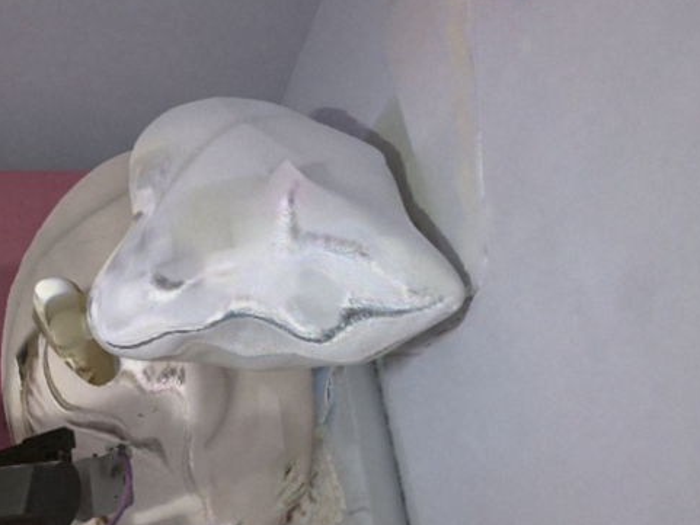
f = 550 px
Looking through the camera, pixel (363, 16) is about 94.1cm away.
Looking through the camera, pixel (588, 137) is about 50.1cm away.
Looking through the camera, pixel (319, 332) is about 60.3cm away.
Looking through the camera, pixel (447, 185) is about 69.9cm away.
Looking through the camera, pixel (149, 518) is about 67.5cm away.
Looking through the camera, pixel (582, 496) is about 48.8cm away.
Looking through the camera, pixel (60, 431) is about 57.8cm away.
